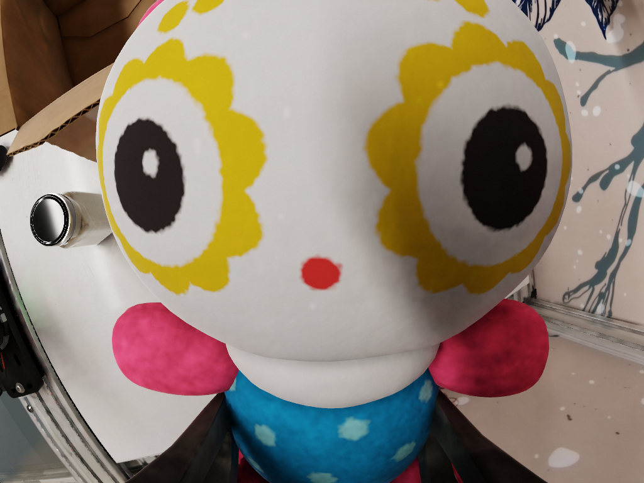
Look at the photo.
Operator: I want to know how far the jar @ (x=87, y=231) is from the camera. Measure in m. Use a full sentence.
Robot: The depth of the jar @ (x=87, y=231) is 0.226 meters.
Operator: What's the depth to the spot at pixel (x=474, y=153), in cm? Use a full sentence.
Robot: Looking through the camera, the spot at pixel (x=474, y=153) is about 3.6 centimeters away.
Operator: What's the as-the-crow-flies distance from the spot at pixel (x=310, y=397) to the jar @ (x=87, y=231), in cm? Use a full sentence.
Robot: Measured in 3D, the distance from the spot at pixel (x=310, y=397) to the jar @ (x=87, y=231) is 26.3 centimeters.
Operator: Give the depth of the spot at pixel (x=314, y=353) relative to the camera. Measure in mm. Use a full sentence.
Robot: Seen from the camera, the spot at pixel (x=314, y=353) lies at a depth of 56 millimeters.
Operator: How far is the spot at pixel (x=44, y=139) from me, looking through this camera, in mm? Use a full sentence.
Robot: In camera coordinates, the spot at pixel (x=44, y=139) has a depth of 104 millimeters.
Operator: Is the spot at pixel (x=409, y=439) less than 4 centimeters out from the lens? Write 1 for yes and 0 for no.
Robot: 0
